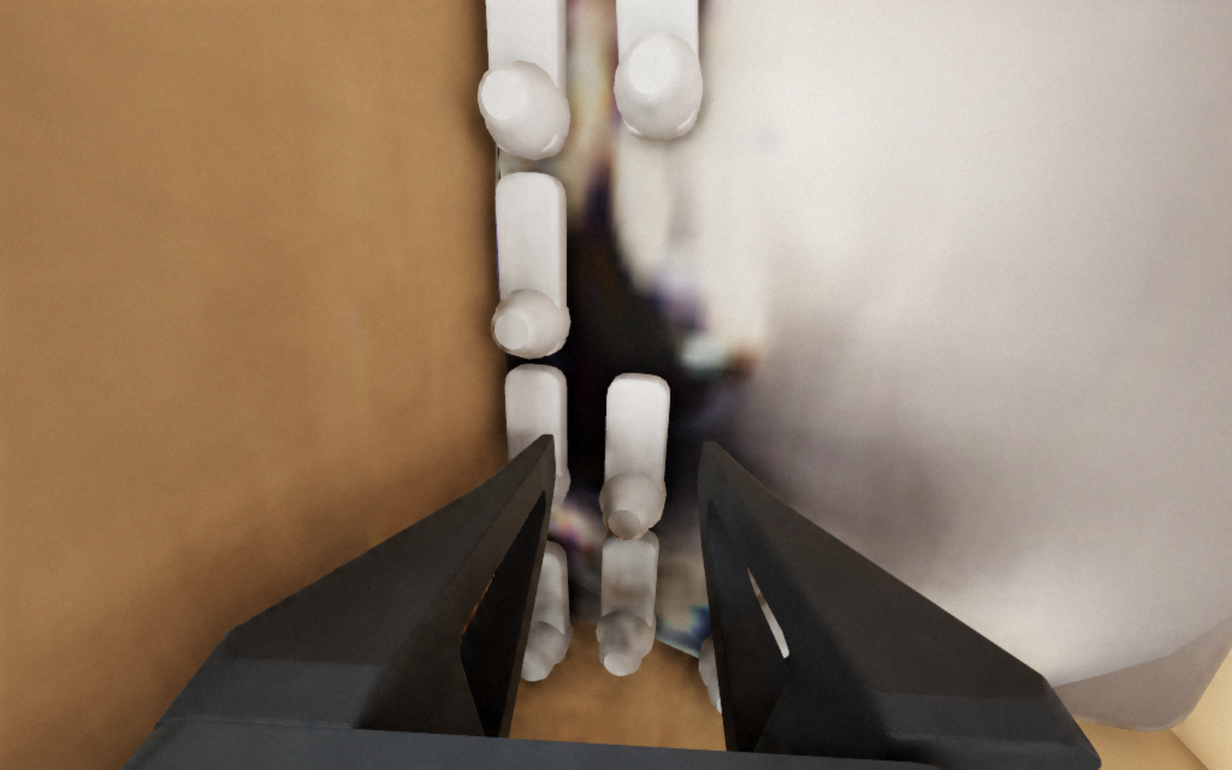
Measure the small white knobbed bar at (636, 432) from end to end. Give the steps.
Real span ~ 4.5 cm
Edge pixels: (629, 540), (641, 374)
Apparent span = sqrt((641 - 629)**2 + (540 - 374)**2) = 166 px
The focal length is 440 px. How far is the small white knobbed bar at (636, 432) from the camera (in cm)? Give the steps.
Depth = focal length * real span / apparent span = 440 * 4.5 / 166 = 11.9 cm
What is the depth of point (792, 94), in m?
0.10
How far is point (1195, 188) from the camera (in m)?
0.09
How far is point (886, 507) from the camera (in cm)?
12.2
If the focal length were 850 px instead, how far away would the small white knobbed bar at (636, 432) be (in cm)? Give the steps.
Depth = focal length * real span / apparent span = 850 * 4.5 / 166 = 23.0 cm
